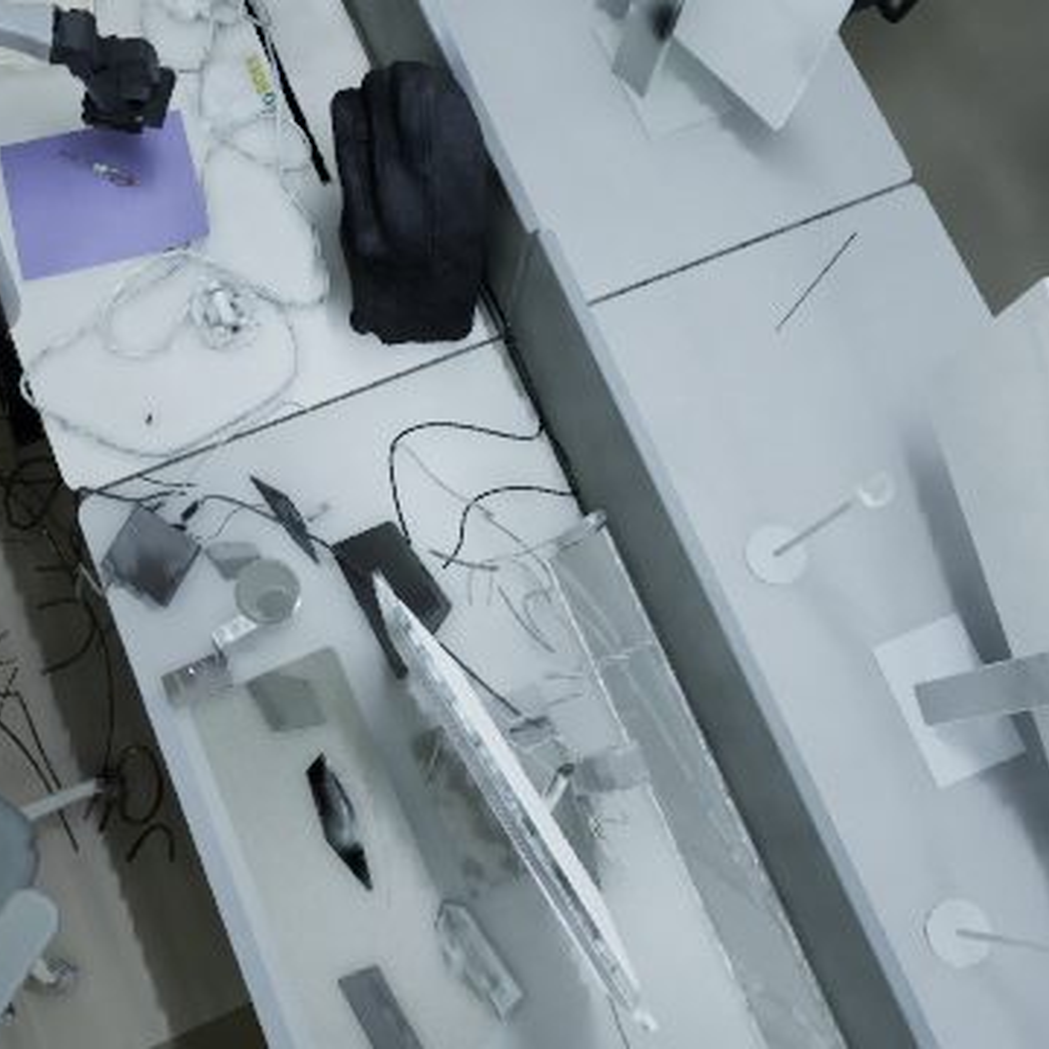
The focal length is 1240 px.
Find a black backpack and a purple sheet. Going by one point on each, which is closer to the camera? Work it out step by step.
Black backpack: pixel (383, 150), depth ~ 171.2 cm
Purple sheet: pixel (48, 228), depth ~ 211.7 cm
Depths: 171.2 < 211.7
Closer to the camera: black backpack
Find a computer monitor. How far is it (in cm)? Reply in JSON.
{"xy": [555, 858], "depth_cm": 145.4}
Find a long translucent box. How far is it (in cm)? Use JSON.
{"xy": [607, 616], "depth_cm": 194.1}
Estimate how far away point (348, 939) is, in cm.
186.7
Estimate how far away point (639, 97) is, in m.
2.20
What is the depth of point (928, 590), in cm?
201.6
